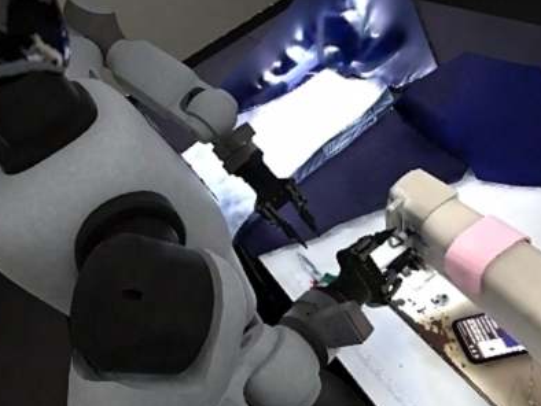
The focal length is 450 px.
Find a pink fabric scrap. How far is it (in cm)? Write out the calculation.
Pixel: (482, 250)
Opposite edges: (452, 281), (509, 225)
Apparent span = sqrt((509 - 452)^2 + (281 - 225)^2) = 80 px
Real span: about 10.4 cm
Distance = focal length * real span / apparent span = 450 * 10.4 / 80 = 58.5 cm
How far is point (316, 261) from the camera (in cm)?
97.4
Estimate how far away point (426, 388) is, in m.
0.72
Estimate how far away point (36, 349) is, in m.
2.16
